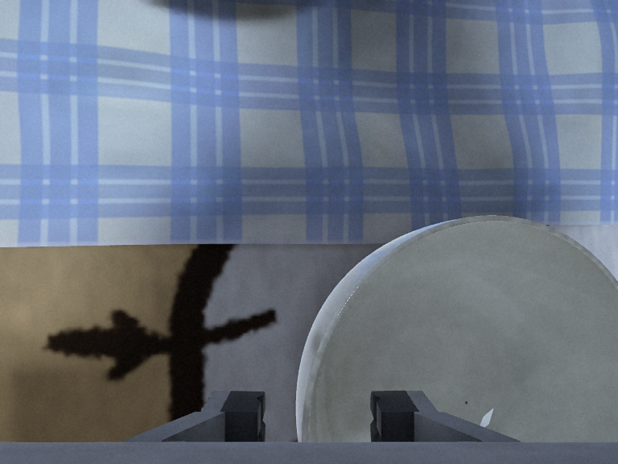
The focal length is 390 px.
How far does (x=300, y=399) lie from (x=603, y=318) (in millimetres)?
129

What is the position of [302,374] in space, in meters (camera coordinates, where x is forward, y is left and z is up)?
(0.132, 0.002, -0.047)

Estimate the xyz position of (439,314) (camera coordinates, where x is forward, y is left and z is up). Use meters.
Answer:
(0.191, -0.063, -0.040)

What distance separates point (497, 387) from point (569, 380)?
0.03 metres

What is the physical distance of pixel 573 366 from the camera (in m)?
0.18

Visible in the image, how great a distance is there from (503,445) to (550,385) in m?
0.15

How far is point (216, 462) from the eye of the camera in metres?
0.06

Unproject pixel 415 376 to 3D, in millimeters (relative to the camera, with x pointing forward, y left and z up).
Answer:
(189, -51, -69)

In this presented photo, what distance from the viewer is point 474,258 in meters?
0.18

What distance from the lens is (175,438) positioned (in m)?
0.08

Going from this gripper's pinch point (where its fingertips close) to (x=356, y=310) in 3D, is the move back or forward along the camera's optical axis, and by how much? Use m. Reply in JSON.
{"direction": "forward", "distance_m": 0.061}

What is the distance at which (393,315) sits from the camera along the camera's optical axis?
0.611ft

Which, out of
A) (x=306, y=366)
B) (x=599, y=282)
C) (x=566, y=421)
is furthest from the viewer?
(x=566, y=421)

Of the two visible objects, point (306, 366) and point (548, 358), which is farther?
point (548, 358)

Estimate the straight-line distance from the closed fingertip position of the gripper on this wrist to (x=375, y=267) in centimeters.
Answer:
4.8

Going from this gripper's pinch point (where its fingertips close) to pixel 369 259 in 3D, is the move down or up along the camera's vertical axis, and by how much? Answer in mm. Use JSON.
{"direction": "up", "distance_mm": 44}

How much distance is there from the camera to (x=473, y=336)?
195mm

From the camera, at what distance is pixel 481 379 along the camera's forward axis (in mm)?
195

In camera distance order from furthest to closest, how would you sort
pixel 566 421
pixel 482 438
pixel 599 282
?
pixel 566 421 > pixel 599 282 > pixel 482 438

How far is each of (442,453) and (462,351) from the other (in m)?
0.14

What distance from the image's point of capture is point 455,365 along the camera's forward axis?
19.3 centimetres

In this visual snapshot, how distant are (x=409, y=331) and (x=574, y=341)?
7.1 cm

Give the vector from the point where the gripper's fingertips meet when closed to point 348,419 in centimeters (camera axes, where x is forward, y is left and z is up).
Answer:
(6.0, -1.5, -3.0)

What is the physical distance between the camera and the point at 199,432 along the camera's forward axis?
0.297ft

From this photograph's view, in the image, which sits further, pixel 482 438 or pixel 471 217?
pixel 471 217

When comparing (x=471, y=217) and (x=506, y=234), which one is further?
(x=506, y=234)
